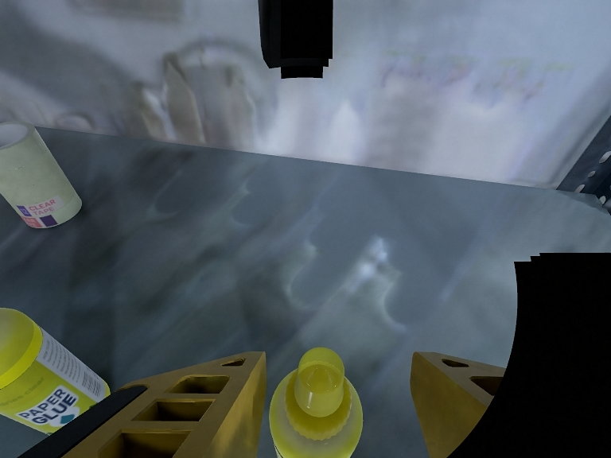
measured depth of the surface at (515, 393) (meters): 0.014
depth of the surface at (0, 309) (meters): 0.132
nearest pick (the surface at (462, 419), the surface at (270, 62)): surface at (270, 62)
